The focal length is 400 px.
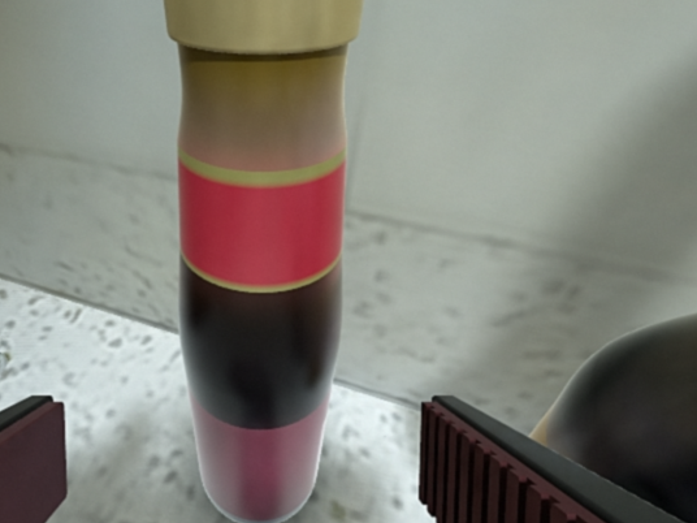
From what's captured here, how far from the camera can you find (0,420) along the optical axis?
5.4 cm

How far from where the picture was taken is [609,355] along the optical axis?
0.400ft

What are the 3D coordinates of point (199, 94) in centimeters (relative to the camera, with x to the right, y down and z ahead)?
(-2.7, -2.8, 6.6)

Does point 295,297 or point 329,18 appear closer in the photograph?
point 329,18

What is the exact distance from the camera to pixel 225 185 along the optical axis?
7.1 centimetres

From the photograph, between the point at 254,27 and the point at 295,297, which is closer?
the point at 254,27

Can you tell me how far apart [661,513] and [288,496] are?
0.125 m

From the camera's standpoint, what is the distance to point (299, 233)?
0.080m

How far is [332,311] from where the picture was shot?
0.101 meters

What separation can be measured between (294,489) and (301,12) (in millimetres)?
148

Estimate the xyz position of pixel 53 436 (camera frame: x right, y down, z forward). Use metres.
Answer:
(-0.060, 0.034, 0.064)

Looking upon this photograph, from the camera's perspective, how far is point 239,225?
0.246ft

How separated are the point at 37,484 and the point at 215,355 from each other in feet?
0.148

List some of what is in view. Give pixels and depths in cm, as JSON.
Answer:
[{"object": "sauce bottle", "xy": [239, 160], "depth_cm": 6.9}]

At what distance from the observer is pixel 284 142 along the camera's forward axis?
0.070 m

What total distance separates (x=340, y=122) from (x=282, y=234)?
0.90 inches

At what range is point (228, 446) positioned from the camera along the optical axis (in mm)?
116
